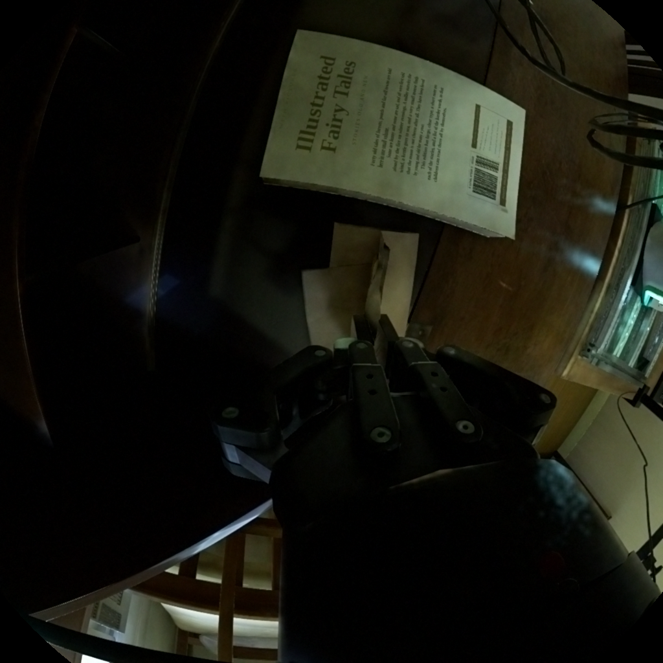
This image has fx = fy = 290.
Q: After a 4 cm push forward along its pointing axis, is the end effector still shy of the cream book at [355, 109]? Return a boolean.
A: True
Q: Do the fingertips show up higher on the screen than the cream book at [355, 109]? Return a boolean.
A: False
